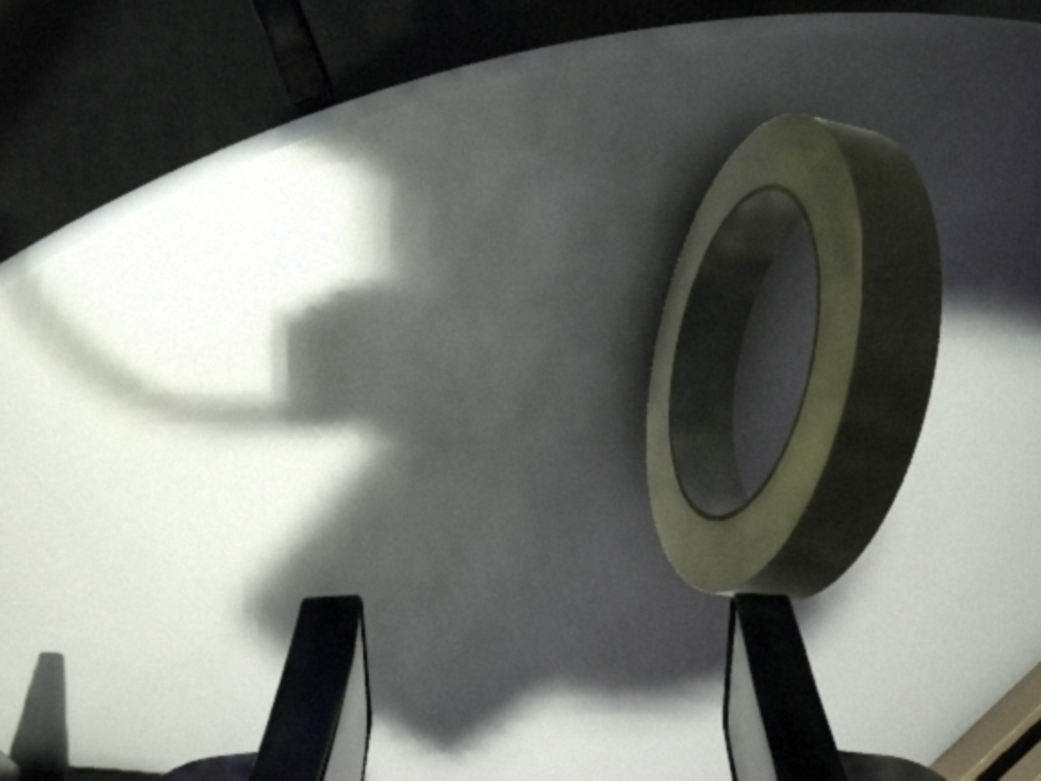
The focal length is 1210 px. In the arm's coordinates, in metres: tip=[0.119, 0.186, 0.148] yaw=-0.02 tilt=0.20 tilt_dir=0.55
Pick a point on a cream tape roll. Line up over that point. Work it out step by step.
Cream tape roll: at (796, 546)
Going straight down, the gripper lands at: (421, 277)
Error right in the image ≈ 0.067 m
Error up in the image ≈ -0.033 m
Image right, in the arm's axes = (cos(yaw), sin(yaw)) = (cos(-0.02), sin(-0.02)) = (1.000, -0.020)
Image up, in the arm's axes = (-sin(yaw), cos(yaw)) = (0.020, 1.000)
Move = error right · image right + error up · image up = 0.067 · (1.000, -0.020) + (-0.033) · (0.020, 1.000) = (0.066, -0.034) m
Target = tip + move = (0.119, 0.186) + (0.066, -0.034) = (0.185, 0.152) m
Length of the move = √(0.066² + (-0.034)²) = 0.074 m
Already lined up (within 0.02 m)? 0.074 ≥ 0.02, so no
